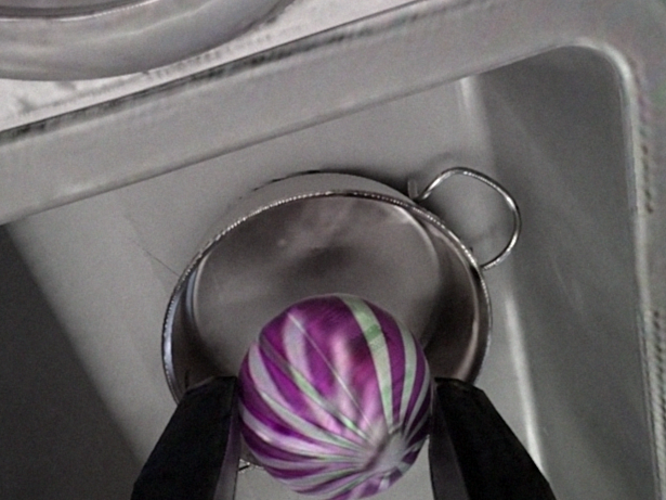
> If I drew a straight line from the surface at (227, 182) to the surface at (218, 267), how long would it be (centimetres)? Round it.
3 centimetres
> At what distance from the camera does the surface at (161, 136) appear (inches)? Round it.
4 inches
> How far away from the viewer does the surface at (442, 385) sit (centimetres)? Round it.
15 centimetres
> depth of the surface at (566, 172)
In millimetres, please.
148 millimetres
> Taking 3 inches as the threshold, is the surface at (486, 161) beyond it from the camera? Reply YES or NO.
YES
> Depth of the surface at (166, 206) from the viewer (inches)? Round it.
7 inches
